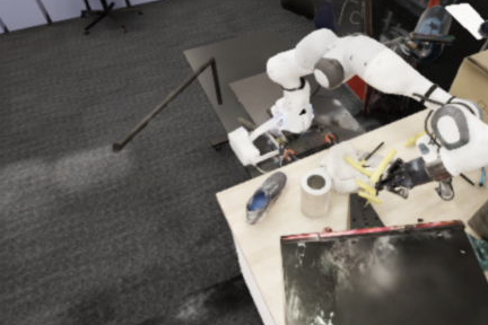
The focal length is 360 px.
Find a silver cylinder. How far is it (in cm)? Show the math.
Pixel: (313, 199)
Opposite edges: (300, 193), (329, 195)
Size in pixels = √((329 − 300)² + (195 − 193)²) = 29 px
True size ≈ 9.6 cm
Distance from the camera = focal length × true size / size in pixels = 360 × 9.6 / 29 = 119.2 cm
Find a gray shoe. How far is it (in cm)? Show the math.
Pixel: (271, 183)
Opposite edges: (246, 222), (283, 172)
Size in pixels = √((283 − 246)² + (222 − 172)²) = 62 px
True size ≈ 23.4 cm
Distance from the camera = focal length × true size / size in pixels = 360 × 23.4 / 62 = 135.9 cm
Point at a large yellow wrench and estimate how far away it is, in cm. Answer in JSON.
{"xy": [392, 154], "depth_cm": 100.5}
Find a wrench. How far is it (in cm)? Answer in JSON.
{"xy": [359, 166], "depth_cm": 137.0}
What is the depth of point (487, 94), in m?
1.32
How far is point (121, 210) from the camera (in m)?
2.28
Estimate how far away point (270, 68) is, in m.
1.38
